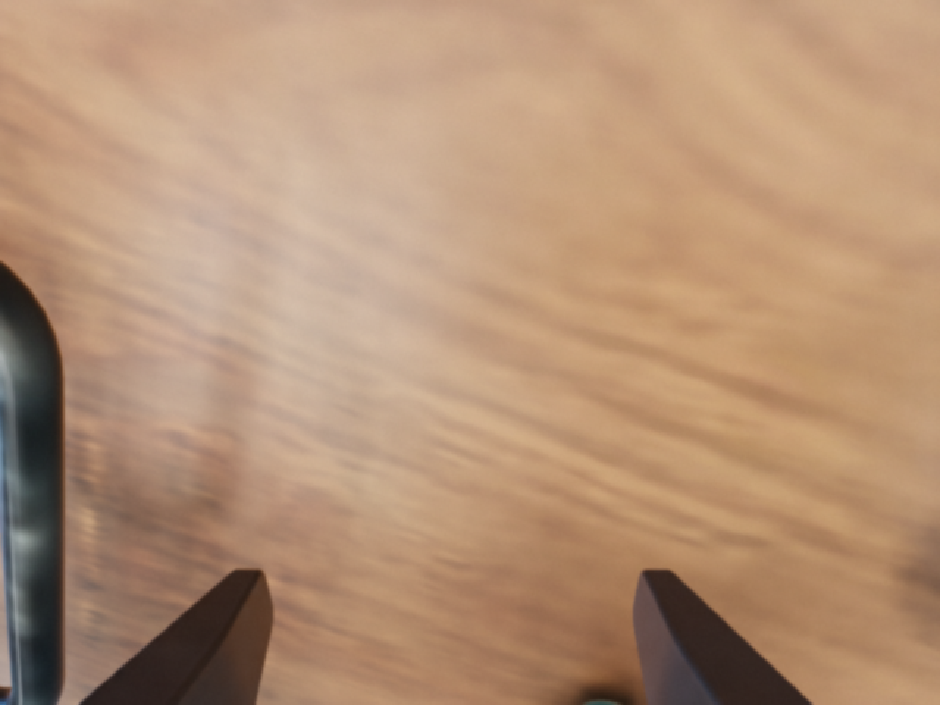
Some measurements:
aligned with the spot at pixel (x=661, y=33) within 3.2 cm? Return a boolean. false
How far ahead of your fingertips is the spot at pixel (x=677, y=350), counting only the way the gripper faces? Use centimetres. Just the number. 3.0
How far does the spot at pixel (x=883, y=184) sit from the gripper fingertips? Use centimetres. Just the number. 8.0
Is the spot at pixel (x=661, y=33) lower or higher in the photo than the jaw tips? higher
